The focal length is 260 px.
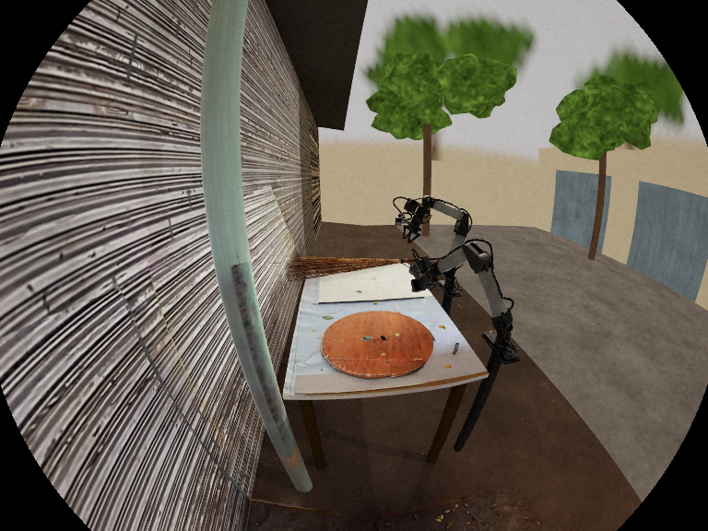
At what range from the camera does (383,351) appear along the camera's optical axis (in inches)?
38.66

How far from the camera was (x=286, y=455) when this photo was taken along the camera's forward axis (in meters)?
0.767

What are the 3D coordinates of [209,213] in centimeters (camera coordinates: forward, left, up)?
(46.8, 29.9, 10.8)

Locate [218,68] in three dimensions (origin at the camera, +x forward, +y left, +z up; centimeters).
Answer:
(36.2, 27.6, 39.9)

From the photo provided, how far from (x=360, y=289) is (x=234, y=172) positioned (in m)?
1.157

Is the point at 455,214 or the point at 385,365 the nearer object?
the point at 385,365

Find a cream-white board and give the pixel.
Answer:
(390, 277)

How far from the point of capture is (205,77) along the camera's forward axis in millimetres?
368

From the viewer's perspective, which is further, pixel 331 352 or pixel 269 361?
pixel 331 352

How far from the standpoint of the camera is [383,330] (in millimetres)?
1124

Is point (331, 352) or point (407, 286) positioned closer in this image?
point (331, 352)

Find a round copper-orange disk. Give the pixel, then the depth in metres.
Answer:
(355, 362), 0.924 metres

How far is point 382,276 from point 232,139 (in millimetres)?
1390

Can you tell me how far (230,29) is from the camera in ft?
1.099

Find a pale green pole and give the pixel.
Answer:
(232, 289)

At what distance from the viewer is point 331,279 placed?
5.501 feet

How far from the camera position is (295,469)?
817mm

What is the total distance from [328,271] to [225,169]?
126.6 centimetres

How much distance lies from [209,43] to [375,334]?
1.155m

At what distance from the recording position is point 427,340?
1.035 metres
